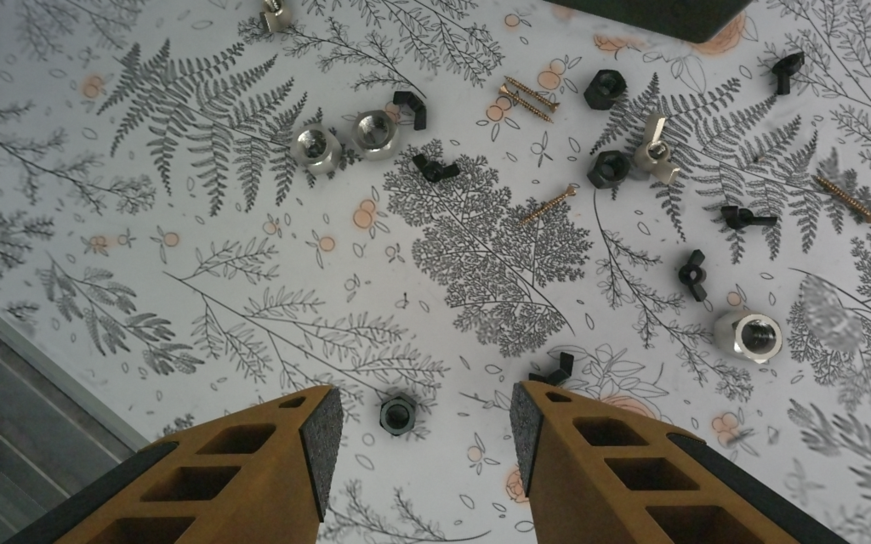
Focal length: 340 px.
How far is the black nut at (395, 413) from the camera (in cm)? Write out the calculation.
Actual span ≈ 1.8 cm
Endpoints: (380, 412), (415, 415)
Span in pixels = sqrt((415 - 380)^2 + (415 - 412)^2) = 35 px
Distance from the camera = focal length * actual span / span in pixels = 340 * 1.8 / 35 = 17.5 cm
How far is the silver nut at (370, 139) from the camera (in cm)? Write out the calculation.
Actual span ≈ 2.4 cm
Endpoints: (358, 149), (392, 121)
Span in pixels = sqrt((392 - 358)^2 + (149 - 121)^2) = 44 px
Distance from the camera = focal length * actual span / span in pixels = 340 * 2.4 / 44 = 18.5 cm
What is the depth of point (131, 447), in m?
0.183
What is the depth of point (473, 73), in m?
0.197
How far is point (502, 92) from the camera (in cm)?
19.1
